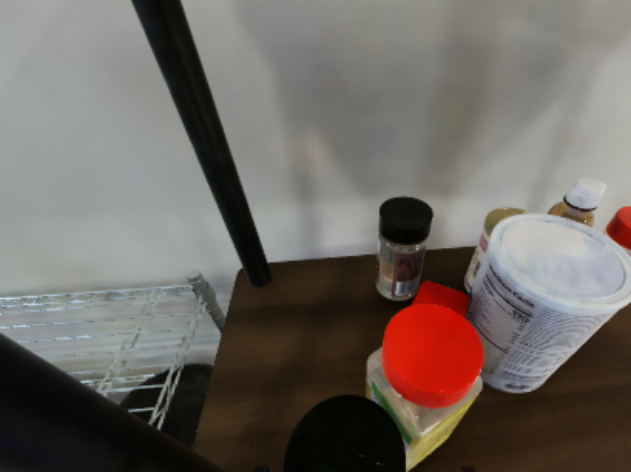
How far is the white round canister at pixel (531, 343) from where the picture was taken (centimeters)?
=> 18.9 centimeters.
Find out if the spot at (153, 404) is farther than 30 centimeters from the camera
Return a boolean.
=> true
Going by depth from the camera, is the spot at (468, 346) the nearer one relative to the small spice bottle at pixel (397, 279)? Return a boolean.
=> true
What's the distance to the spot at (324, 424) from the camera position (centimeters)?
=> 13.2 centimeters or so.
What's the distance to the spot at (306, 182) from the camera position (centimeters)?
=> About 47.2 centimeters.
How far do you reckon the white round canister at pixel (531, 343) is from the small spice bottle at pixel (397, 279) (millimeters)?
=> Roughly 150 millimeters.
